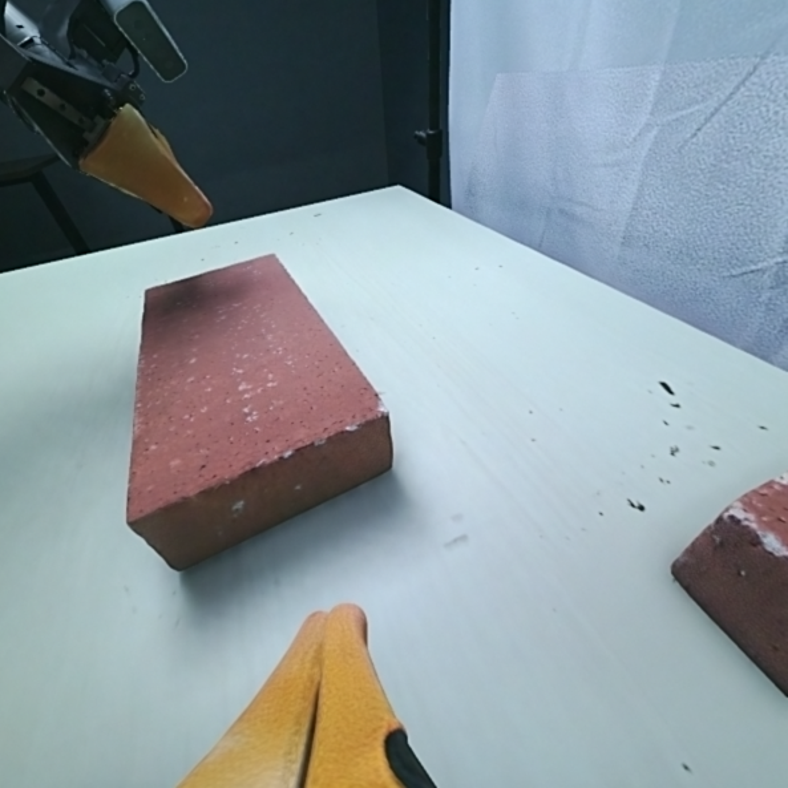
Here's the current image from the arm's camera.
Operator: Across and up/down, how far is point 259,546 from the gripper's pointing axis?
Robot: Left 4.4cm, down 2.0cm
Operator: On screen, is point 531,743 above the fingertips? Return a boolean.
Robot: False
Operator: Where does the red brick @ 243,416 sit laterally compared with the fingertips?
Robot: Left 5.2cm
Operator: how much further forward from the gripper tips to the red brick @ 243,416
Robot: 9.3cm
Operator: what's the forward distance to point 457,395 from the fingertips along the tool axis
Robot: 15.5cm
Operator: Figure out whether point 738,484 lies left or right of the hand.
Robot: Right
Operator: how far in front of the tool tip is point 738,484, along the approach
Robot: 8.9cm
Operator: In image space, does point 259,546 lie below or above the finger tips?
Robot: Above
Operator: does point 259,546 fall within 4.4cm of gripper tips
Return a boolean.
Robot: False
